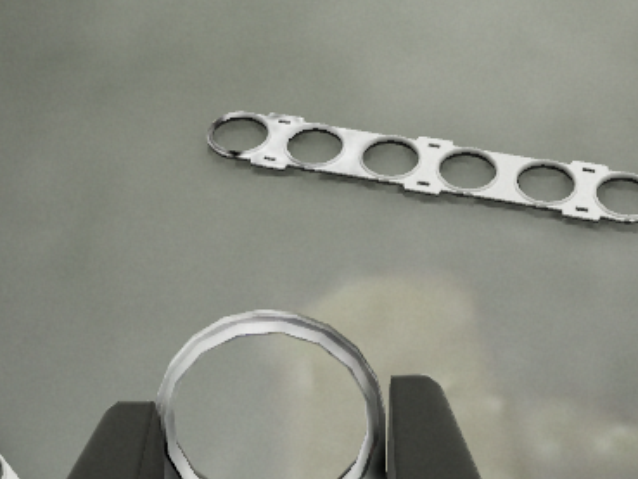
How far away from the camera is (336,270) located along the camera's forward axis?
375mm

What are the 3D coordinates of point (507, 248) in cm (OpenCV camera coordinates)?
(4.5, 0.2, 38.0)

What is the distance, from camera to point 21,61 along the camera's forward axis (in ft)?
1.413

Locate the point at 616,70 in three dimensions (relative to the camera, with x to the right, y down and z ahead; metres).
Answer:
(0.081, -0.046, 0.427)

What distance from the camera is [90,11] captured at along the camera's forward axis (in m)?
0.446

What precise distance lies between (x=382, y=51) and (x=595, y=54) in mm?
59

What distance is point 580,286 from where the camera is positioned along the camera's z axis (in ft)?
1.218

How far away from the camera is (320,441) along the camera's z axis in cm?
34.1

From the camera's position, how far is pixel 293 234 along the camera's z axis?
0.384 meters

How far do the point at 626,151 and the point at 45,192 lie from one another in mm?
148

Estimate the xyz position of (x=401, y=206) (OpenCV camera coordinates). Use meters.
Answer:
(0.021, -0.008, 0.390)

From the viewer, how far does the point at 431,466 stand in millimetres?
99

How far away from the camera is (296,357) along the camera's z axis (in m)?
0.357

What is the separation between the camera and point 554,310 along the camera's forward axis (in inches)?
14.41
